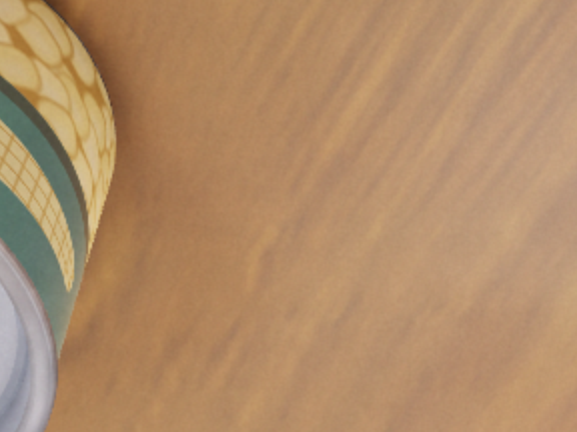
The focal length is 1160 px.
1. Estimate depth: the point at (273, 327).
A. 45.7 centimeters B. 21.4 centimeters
B
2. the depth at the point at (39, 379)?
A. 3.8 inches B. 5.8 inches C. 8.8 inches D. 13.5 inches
B
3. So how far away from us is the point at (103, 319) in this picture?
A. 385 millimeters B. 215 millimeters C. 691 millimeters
B
